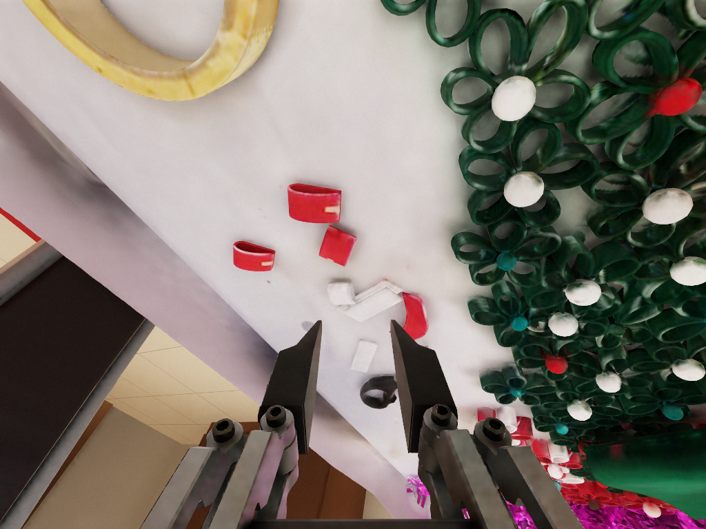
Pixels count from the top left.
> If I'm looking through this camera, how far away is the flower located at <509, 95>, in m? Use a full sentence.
The flower located at <509, 95> appears at a camera distance of 0.101m.
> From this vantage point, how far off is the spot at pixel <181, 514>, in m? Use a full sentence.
The camera's distance to the spot at pixel <181, 514> comes out to 0.060m.
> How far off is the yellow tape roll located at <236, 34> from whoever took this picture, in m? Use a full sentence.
The range from the camera to the yellow tape roll located at <236, 34> is 0.106m.
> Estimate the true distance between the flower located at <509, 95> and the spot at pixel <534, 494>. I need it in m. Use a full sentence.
The distance from the flower located at <509, 95> to the spot at pixel <534, 494> is 0.106m.
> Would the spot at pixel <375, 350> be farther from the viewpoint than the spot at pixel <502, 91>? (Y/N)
Y
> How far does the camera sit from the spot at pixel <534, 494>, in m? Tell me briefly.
The spot at pixel <534, 494> is at a depth of 0.063m.
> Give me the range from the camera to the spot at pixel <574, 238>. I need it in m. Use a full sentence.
Along the camera's viewing axis, the spot at pixel <574, 238> is 0.148m out.
